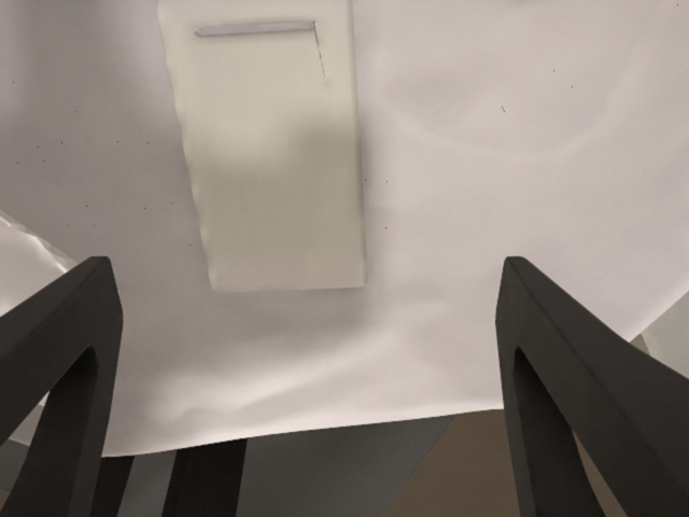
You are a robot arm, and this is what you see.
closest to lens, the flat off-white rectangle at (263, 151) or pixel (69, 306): Pixel (69, 306)
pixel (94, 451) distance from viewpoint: 11.9 centimetres
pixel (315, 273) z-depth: 21.7 centimetres
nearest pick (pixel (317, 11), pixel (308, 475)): Pixel (317, 11)
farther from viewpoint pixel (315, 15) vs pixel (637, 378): Pixel (315, 15)
